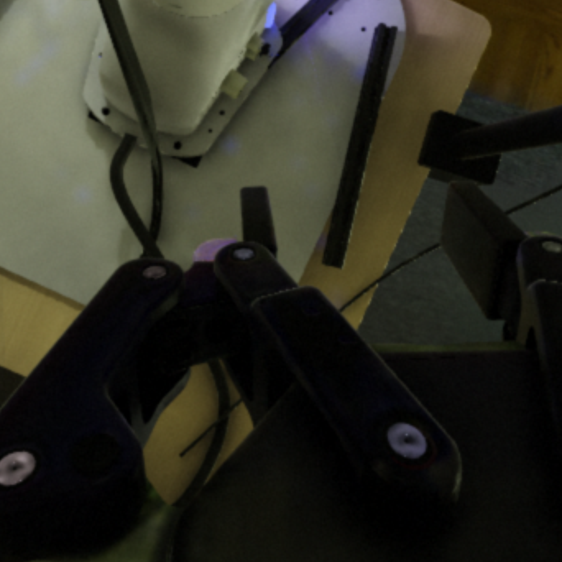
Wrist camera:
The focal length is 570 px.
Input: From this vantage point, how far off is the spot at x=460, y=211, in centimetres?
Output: about 15.2 cm
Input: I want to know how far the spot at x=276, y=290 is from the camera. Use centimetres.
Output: about 10.7 cm
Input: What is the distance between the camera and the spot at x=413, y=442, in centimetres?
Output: about 7.2 cm
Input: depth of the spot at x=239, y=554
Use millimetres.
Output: about 68 mm
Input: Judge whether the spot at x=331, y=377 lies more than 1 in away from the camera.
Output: yes
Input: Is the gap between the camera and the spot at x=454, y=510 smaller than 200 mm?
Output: yes
